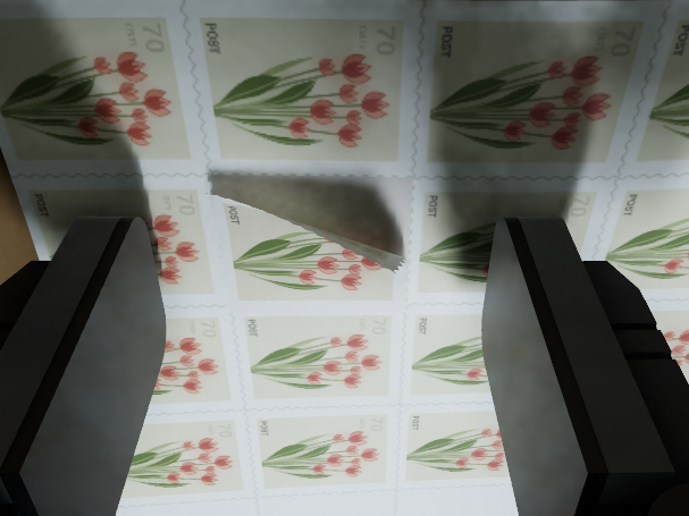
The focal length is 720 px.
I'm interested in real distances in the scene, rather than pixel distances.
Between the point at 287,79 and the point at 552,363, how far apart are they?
42mm

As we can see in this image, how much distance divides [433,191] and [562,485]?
4.1cm

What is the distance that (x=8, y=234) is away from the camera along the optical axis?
9.8 cm

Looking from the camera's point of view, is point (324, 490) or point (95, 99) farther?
point (324, 490)

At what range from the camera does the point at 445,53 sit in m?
0.077

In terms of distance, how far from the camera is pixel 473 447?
0.407ft

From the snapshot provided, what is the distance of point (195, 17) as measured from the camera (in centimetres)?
7.7

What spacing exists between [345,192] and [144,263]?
0.085 feet

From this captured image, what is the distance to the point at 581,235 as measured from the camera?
94 mm

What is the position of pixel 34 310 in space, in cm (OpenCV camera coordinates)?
(-3.0, 0.5, 6.9)

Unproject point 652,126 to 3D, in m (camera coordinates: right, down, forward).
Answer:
(0.036, -0.015, 0.083)

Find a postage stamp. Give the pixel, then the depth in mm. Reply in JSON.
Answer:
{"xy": [265, 253], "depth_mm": 95}

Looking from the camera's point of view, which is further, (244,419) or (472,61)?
(244,419)

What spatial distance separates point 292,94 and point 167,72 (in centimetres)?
1.4

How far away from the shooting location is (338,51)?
7.8 cm

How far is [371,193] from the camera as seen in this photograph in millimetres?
90

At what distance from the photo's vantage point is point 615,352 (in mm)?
64
